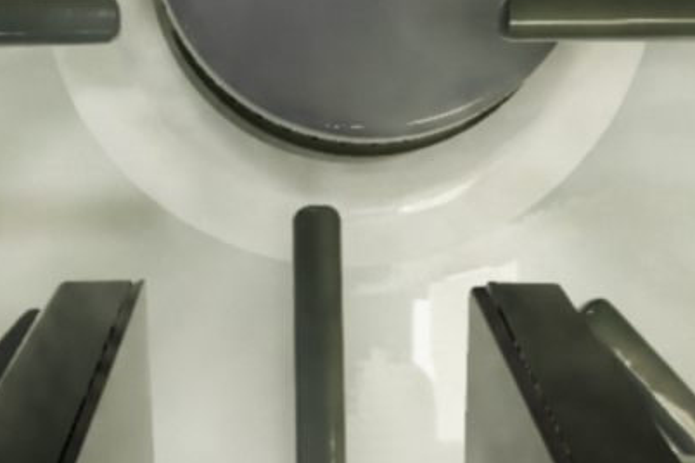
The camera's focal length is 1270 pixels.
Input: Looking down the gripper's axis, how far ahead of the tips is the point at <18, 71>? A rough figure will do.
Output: about 0.12 meters
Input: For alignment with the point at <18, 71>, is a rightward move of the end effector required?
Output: no
